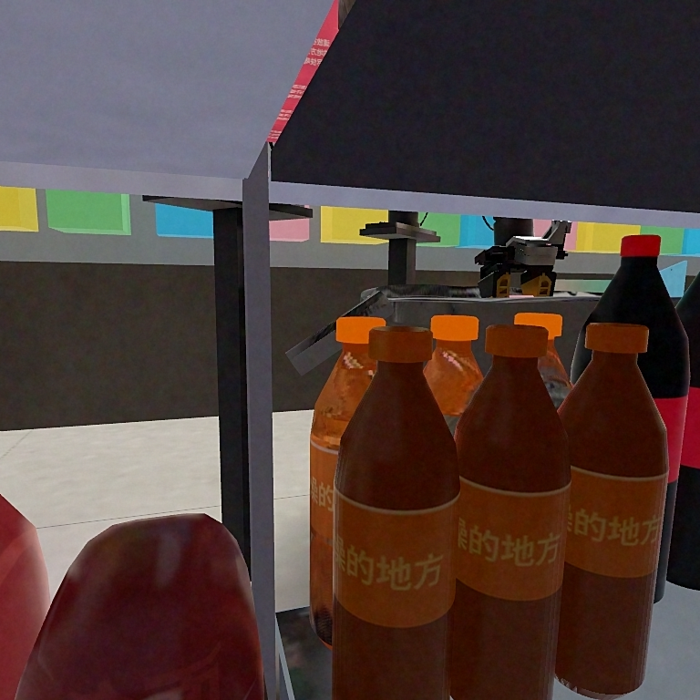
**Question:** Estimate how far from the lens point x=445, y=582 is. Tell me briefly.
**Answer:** About 27.6 centimeters from the camera.

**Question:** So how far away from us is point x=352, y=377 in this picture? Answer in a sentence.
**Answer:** The depth is 35.2 centimeters.

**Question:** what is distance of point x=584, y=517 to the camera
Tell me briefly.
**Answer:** Estimated at 32.1 centimeters.

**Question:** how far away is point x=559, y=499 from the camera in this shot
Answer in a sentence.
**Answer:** The camera is 28.9 centimeters from point x=559, y=499.

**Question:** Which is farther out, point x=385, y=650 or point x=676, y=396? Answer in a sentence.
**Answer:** My answer is point x=676, y=396.

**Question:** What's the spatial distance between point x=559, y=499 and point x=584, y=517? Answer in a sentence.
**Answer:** It comes to 5.0 centimeters.

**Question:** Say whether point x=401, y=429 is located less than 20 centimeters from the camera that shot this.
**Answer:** no

